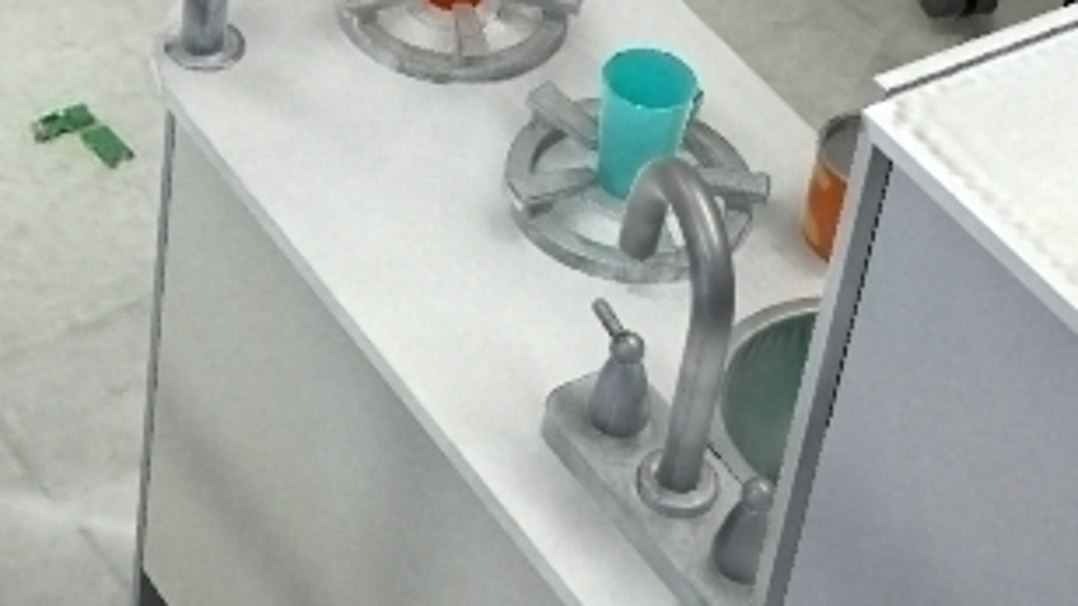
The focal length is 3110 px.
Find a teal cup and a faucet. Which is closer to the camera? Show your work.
Teal cup: pixel (638, 134), depth ≈ 157.2 cm
Faucet: pixel (698, 380), depth ≈ 139.0 cm
Comparison: 139.0 < 157.2
Closer: faucet
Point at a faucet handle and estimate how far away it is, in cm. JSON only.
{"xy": [621, 411], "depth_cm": 145.6}
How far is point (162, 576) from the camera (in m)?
1.863
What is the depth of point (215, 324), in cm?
170.1
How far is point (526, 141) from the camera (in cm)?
163.6
